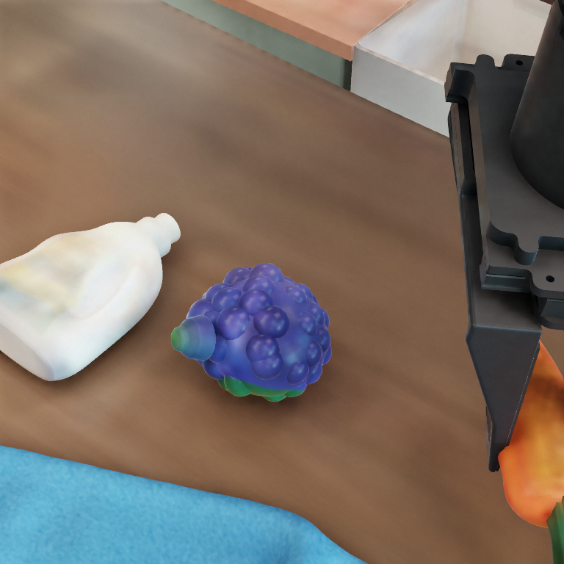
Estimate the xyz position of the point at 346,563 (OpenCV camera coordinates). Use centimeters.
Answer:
(2.2, 9.6, 42.8)

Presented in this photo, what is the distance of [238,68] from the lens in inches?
26.45

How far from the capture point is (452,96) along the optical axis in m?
0.408

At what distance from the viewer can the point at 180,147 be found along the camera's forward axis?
24.33 inches

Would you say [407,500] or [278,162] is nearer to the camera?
[407,500]

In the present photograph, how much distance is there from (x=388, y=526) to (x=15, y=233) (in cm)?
22.6

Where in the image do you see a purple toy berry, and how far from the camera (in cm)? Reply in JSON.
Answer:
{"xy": [276, 344], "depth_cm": 46.2}

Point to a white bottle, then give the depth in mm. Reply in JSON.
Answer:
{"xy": [56, 292], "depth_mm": 503}

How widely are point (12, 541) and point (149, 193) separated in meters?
0.207

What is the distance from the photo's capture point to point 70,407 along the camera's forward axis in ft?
1.608

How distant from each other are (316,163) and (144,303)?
0.139m

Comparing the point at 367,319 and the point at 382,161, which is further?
the point at 382,161

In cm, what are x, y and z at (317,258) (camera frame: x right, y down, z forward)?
(1.6, -1.1, 55.8)

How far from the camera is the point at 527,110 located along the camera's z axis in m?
0.359

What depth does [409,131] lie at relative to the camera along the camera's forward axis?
2.069 ft

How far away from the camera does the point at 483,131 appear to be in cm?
37.9

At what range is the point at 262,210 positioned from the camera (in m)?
0.583

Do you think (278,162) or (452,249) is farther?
(278,162)

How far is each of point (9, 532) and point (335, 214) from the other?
22.2 cm
